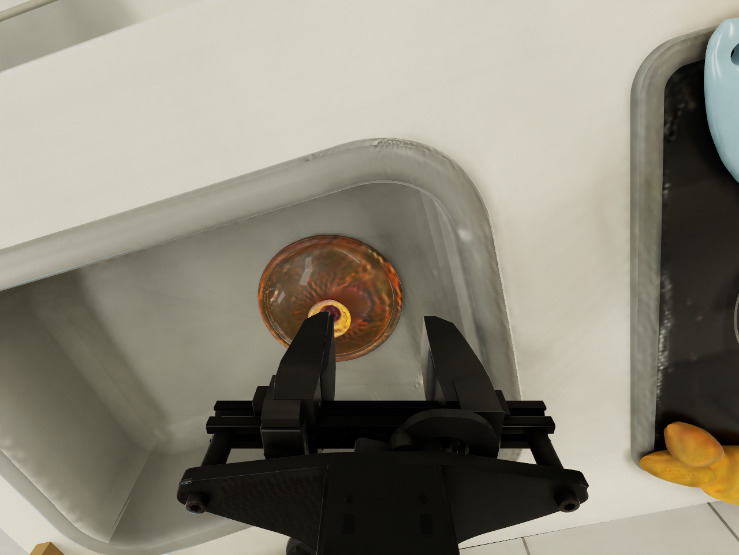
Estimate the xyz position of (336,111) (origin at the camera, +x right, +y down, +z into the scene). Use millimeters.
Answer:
(-10, -53, 130)

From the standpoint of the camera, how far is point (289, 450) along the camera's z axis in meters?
0.110

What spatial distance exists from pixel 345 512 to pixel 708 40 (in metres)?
0.162

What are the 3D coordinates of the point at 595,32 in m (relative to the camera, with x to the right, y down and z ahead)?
(0.068, -0.073, 0.121)

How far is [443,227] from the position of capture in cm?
18.7

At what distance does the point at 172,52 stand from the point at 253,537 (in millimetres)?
236

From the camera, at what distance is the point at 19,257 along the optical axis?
0.470ft

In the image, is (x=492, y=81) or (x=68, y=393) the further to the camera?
(x=68, y=393)

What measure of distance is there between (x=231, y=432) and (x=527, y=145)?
0.129 meters

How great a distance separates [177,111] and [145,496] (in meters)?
0.226

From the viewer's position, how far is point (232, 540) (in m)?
0.226

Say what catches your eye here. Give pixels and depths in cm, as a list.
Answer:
- orange toy [699, 449]: 17.9 cm
- amber pot lid [296, 287]: 21.9 cm

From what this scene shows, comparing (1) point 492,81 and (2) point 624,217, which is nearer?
(1) point 492,81

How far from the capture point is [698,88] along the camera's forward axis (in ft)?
0.409

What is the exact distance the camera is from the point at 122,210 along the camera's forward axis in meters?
0.143

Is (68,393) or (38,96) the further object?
(68,393)

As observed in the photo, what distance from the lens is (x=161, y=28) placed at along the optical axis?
0.119 m

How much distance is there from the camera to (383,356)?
253 mm
